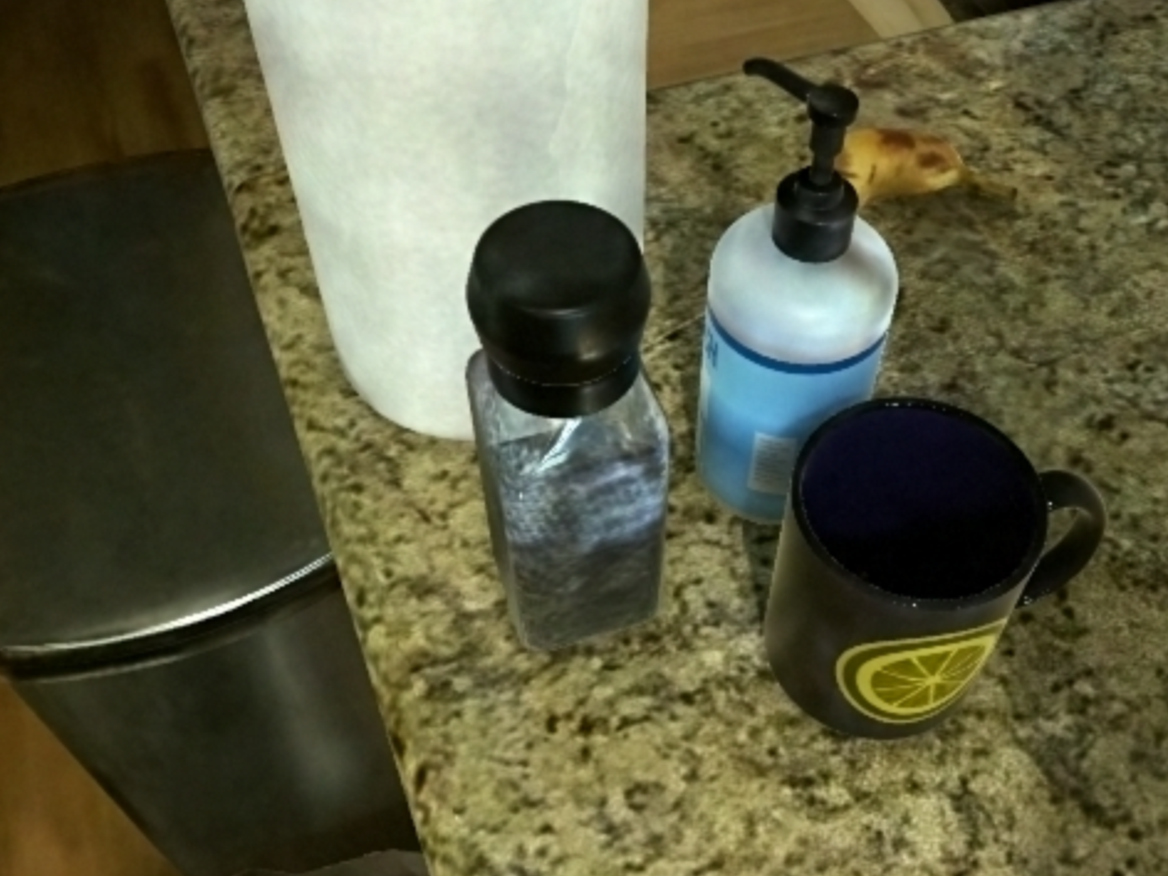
How wide should I open the fingers to get around the black mug? Roughly is fine.

About 12 centimeters.

how far away is the clear bottle at (567, 478) from the camera in this shot
Roughly is fine.

About 37 centimeters.

